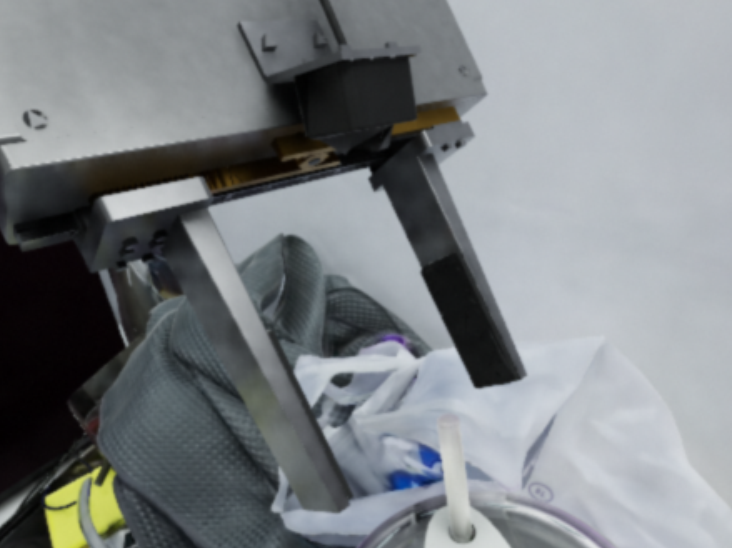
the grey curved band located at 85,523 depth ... 384 mm.
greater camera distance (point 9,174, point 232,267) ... Point 232,267.
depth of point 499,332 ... 192 mm.
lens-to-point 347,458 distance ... 397 mm.
